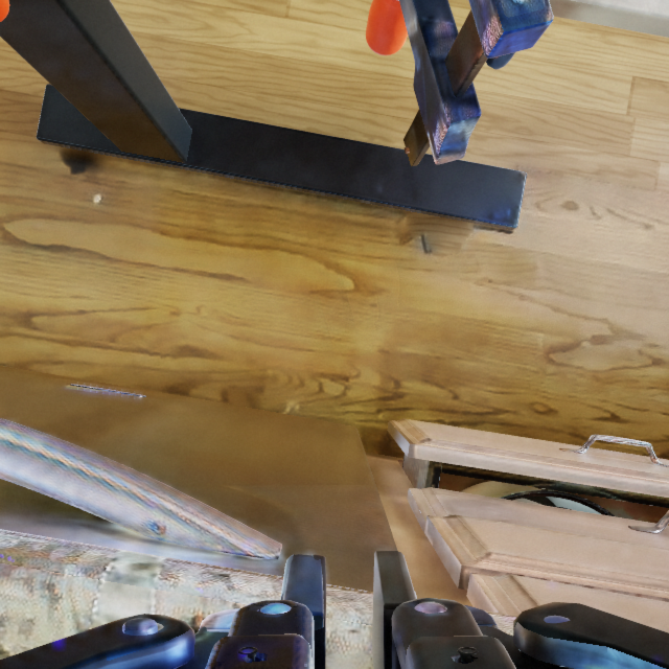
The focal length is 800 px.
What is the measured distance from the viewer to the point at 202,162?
3.582 ft

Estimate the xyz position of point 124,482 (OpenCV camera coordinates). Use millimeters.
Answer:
(-86, 61, 331)

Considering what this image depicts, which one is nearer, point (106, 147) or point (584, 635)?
point (584, 635)

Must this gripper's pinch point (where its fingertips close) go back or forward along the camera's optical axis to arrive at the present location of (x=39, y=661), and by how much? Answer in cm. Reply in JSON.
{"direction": "back", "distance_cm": 6.3}

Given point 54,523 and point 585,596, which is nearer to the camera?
point 54,523

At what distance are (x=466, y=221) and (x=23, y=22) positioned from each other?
643 mm

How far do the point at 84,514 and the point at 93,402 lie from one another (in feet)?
1.428

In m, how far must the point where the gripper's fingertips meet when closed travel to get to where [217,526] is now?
0.177

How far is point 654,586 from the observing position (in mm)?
449

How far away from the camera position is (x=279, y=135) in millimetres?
1093

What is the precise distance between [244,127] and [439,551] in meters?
0.741

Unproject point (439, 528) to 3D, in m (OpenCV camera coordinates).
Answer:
(0.071, 0.130, 0.541)

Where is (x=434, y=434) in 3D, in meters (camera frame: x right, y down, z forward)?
(0.103, 0.103, 0.833)

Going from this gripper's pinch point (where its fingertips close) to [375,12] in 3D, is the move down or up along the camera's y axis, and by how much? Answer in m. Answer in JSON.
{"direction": "up", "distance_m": 0.237}

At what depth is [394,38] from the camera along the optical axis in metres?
0.471

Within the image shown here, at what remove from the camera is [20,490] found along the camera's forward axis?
0.373 m

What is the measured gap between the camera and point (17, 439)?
33.3 cm

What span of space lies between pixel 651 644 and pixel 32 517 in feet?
0.923

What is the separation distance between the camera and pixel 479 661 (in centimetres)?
9.2

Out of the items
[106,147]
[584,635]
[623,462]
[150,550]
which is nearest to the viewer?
[584,635]

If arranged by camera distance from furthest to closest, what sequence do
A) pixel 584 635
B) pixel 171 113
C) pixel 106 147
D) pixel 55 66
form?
pixel 106 147 > pixel 171 113 > pixel 55 66 > pixel 584 635

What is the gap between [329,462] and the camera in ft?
2.118

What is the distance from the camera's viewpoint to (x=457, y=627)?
4.46 inches

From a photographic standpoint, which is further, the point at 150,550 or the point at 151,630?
the point at 150,550

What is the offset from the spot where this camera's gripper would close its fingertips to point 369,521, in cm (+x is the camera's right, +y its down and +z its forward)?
(1.6, 4.9, 27.9)
